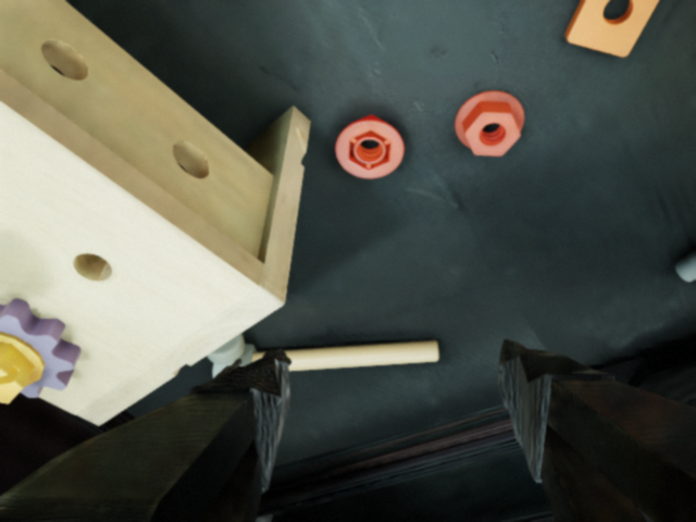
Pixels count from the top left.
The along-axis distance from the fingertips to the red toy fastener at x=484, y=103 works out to 18.4cm.
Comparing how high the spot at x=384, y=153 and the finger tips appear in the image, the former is higher.
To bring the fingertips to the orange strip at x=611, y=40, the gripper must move 10.6cm right, 4.9cm up and 17.3cm forward.
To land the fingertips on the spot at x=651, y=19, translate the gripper 12.4cm right, 5.7cm up and 17.7cm forward.
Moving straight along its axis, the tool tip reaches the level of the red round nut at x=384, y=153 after 18.5cm.
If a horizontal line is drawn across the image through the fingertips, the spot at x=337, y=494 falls below it.
